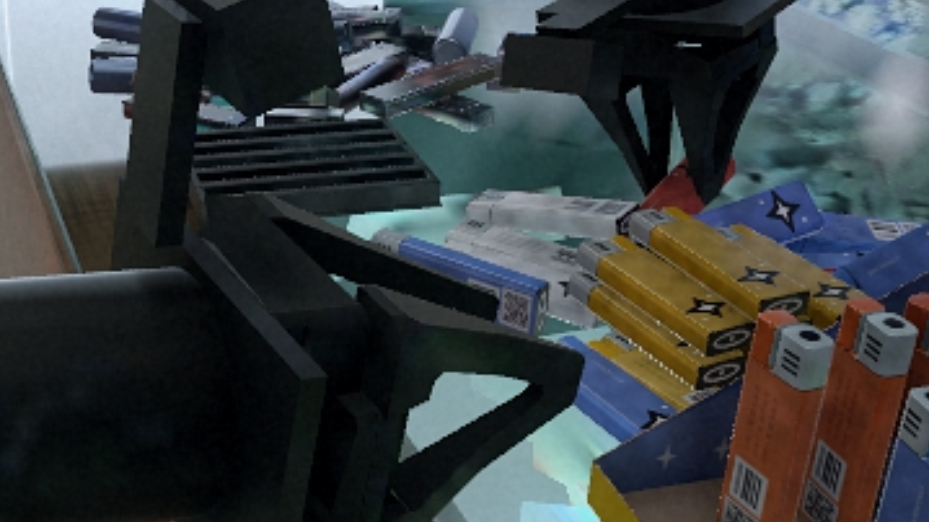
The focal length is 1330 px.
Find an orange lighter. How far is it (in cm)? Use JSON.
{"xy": [777, 427], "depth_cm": 40.7}
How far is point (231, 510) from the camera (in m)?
0.28
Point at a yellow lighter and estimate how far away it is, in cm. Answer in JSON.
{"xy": [710, 332], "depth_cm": 49.5}
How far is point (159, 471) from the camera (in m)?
0.27
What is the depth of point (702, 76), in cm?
57.0
